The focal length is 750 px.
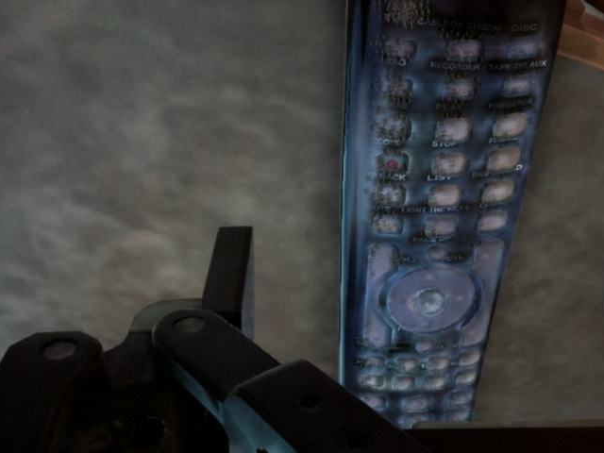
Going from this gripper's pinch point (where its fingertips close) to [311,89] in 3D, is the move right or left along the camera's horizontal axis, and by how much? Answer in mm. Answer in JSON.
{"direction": "left", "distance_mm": 26}

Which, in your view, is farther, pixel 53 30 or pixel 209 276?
pixel 53 30

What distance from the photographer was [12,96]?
0.656ft

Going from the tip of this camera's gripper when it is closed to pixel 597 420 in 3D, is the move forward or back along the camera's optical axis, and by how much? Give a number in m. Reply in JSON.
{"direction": "back", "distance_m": 0.072}

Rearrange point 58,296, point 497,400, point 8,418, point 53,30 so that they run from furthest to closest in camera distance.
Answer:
point 497,400 → point 58,296 → point 53,30 → point 8,418

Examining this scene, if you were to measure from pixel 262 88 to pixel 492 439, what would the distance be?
126mm

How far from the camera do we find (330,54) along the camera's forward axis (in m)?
0.192

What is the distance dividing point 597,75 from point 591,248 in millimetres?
62

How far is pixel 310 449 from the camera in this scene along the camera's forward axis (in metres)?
0.085

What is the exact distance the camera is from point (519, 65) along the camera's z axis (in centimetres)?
17.3

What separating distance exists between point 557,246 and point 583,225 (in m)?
0.011

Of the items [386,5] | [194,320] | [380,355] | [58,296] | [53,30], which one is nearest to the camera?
[194,320]

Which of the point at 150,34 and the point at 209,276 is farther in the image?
the point at 150,34

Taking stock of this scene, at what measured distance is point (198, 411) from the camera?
0.115 meters

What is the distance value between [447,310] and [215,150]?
8.0cm

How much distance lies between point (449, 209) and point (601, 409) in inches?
5.48

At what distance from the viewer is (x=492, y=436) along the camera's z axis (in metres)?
0.096

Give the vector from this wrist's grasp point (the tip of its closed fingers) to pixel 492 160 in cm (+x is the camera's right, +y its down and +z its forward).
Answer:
(1.9, -2.1, 1.5)

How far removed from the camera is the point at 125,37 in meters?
0.189

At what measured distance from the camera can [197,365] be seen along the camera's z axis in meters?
0.105

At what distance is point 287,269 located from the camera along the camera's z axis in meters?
0.240

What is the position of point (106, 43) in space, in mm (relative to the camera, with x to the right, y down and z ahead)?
(-50, -46, 190)

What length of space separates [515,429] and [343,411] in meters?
0.024

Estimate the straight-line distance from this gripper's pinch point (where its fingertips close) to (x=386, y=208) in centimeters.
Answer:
2.7

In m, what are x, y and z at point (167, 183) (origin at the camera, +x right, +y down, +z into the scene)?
(-0.039, -0.012, 0.218)

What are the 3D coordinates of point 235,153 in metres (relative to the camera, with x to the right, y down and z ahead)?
(-0.019, -0.021, 0.211)

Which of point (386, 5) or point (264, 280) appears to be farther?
point (264, 280)
